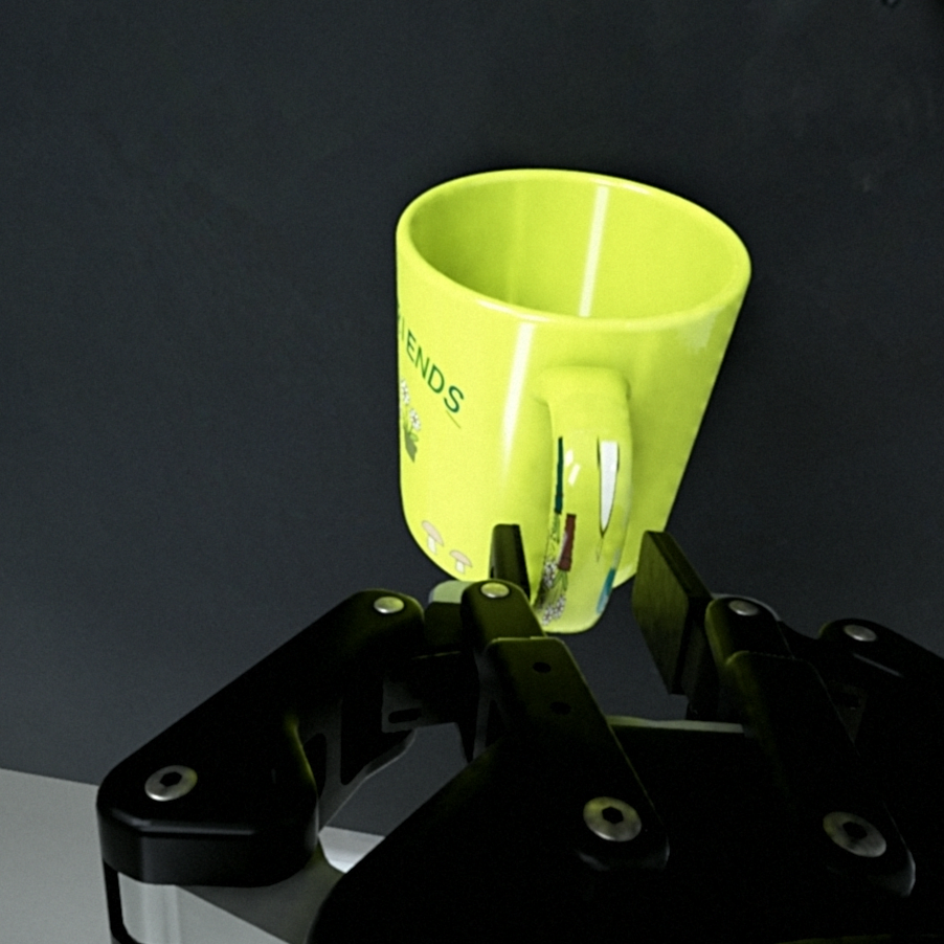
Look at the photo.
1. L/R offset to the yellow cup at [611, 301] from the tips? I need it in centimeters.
right by 1.9 centimeters
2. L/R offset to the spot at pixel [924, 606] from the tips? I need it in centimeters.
right by 18.5 centimeters
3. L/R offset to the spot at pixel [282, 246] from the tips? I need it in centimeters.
left by 8.5 centimeters
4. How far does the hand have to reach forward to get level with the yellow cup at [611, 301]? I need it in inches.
about 2.9 inches
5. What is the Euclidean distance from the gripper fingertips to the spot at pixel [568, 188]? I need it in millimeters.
about 110 millimeters
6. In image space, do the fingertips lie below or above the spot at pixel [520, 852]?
above
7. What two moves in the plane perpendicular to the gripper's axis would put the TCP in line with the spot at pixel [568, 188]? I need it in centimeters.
right by 0.3 centimeters; up by 8.8 centimeters
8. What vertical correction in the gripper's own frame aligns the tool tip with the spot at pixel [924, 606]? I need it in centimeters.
down by 8.7 centimeters
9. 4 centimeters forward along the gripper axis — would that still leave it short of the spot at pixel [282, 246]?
yes
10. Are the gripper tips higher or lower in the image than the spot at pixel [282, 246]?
lower
